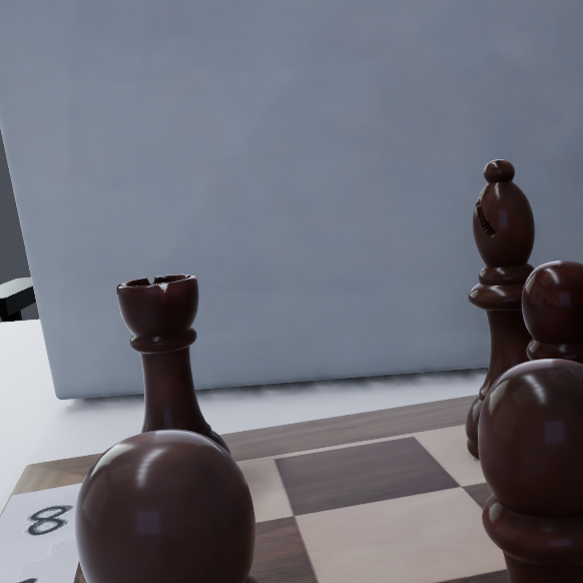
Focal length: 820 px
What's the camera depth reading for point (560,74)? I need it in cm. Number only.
29.1
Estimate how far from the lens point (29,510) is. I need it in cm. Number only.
20.6
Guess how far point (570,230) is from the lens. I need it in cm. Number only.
30.6
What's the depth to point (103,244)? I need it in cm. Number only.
33.0
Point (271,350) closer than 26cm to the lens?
no
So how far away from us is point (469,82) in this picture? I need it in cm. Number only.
29.5
